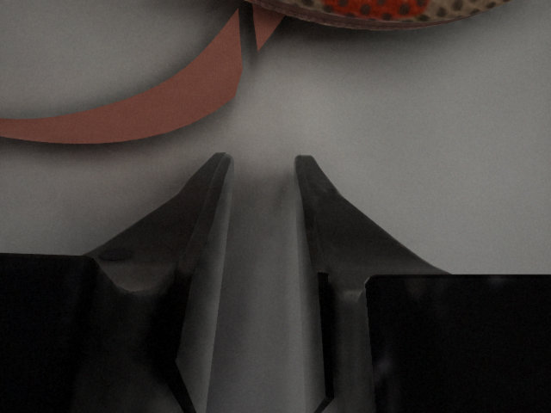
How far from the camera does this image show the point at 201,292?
0.086 m

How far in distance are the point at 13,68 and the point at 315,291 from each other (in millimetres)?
118

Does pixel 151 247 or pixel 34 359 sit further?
pixel 151 247

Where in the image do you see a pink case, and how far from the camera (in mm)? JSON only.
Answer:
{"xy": [201, 93], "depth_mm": 140}

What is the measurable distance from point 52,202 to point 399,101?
0.333 feet

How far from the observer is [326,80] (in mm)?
158

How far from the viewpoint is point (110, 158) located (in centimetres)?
15.7

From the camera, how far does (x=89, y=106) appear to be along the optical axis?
0.507ft

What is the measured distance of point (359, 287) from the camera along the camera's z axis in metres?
0.062

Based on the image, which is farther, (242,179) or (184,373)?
(242,179)

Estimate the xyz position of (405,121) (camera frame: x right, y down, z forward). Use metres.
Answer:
(0.037, -0.024, 0.161)

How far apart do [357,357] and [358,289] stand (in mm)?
18

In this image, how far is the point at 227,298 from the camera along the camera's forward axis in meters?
0.165

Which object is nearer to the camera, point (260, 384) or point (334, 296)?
point (334, 296)

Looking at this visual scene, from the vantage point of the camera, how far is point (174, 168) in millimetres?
159

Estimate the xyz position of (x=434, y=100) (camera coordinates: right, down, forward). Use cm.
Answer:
(4.5, -3.0, 16.1)

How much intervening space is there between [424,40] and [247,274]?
0.083m

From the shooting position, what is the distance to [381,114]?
0.160 meters
